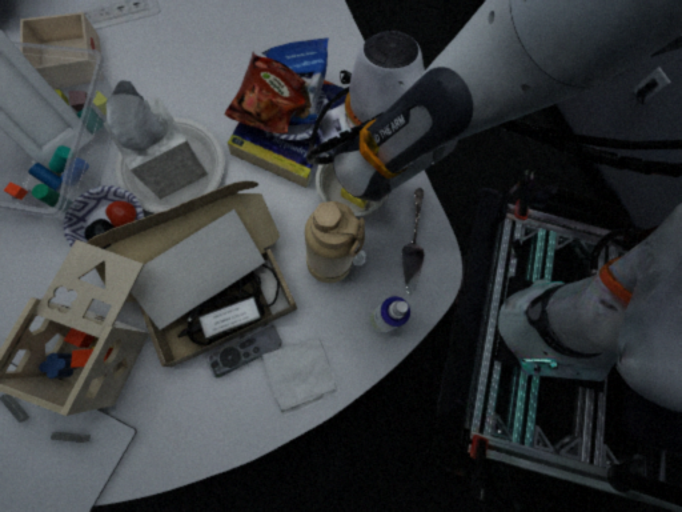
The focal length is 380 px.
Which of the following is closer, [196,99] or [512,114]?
[512,114]

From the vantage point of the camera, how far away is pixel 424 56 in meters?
1.911

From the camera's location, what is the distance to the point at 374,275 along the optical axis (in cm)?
79.7

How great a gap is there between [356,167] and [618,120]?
159.6 centimetres

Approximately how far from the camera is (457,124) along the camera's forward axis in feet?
1.080

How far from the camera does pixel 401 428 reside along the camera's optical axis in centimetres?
144.3

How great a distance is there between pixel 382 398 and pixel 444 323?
38.6 centimetres

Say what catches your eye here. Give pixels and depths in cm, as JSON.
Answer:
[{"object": "red snack bag", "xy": [265, 90], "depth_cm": 73.8}, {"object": "grey tissue box", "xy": [169, 166], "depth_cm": 73.7}, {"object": "dark grey remote control", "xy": [223, 358], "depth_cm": 72.8}, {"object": "wooden shape sorter cube", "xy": [111, 378], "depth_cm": 65.6}, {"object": "open brown cardboard box", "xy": [261, 227], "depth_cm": 74.5}]

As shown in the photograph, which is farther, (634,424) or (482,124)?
(634,424)

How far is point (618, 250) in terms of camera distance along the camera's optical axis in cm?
80.3

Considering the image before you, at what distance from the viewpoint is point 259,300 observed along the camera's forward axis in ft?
2.394

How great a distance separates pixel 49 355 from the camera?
67.1 cm

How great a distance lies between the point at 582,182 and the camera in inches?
69.81

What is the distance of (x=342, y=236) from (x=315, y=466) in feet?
3.769

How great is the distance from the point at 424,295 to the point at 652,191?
133.0cm

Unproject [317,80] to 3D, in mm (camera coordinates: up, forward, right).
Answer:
(347, 756, -46)

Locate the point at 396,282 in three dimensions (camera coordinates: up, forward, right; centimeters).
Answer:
(-5.4, 79.6, 11.5)

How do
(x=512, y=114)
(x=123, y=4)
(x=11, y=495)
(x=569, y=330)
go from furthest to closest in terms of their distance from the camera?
(x=123, y=4) → (x=11, y=495) → (x=569, y=330) → (x=512, y=114)
